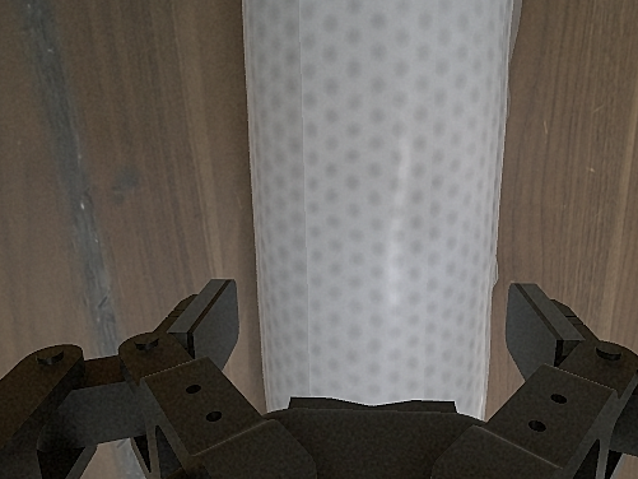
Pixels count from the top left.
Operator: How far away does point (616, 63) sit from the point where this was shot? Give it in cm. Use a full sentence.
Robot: Seen from the camera, point (616, 63) lies at a depth of 28.8cm.
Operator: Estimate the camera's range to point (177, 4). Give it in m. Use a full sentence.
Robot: Point (177, 4) appears at a camera distance of 0.268m.
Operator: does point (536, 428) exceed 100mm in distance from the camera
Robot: No
